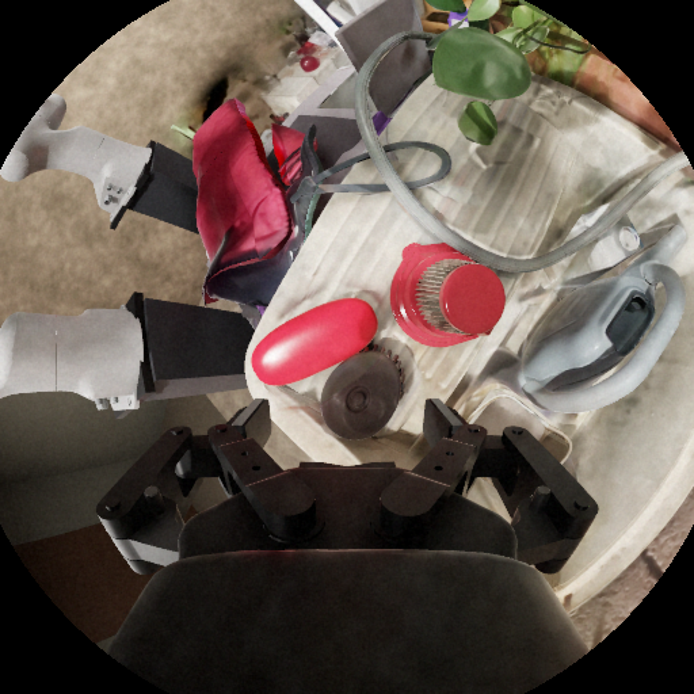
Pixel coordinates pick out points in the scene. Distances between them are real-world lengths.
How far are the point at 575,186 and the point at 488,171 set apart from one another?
213 millimetres

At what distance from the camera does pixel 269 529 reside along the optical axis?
4.9 centimetres

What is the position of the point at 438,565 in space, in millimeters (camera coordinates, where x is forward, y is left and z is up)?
(19, -9, -22)

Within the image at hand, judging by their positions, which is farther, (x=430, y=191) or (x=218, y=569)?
(x=430, y=191)

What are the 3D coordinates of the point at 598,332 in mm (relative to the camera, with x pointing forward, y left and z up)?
(196, -266, 15)

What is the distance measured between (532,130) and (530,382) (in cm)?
33.6

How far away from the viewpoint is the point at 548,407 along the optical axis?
0.767 feet

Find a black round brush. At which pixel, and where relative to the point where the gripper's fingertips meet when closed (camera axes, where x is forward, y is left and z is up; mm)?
(349, 395), offset (92, -2, -7)

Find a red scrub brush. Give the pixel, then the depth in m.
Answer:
(344,325), 0.231 m

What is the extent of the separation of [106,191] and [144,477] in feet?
2.441

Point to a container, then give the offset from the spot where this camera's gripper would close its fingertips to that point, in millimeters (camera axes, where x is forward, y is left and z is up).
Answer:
(557, 443), offset (157, -324, -112)

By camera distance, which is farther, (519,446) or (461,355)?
(461,355)

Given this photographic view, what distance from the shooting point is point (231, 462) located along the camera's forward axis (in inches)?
2.63

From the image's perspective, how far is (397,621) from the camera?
1.3 centimetres

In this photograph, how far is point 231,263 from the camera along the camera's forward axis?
0.963 feet

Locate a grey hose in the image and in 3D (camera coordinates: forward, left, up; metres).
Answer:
[435, 222], at (0.212, -0.079, 0.110)

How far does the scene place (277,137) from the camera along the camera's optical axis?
34.3cm

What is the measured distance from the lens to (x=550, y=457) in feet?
0.223

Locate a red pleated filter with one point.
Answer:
(456, 283)

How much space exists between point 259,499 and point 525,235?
12.79 inches

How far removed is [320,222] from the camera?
0.249 m

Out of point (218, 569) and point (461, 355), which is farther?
point (461, 355)
